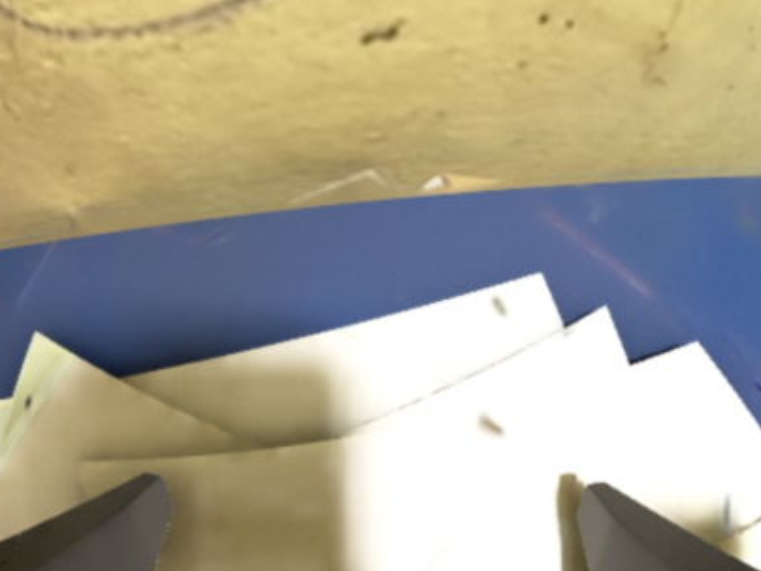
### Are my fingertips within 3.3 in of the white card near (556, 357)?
Yep.

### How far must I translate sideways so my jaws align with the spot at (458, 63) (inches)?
right by 0.8

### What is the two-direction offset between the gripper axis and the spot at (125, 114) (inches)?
left by 2.5 / up by 3.2

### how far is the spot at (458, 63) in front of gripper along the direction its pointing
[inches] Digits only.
1.5

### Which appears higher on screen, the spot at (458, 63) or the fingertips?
The spot at (458, 63).

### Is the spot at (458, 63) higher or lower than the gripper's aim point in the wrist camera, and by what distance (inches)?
up by 3.6

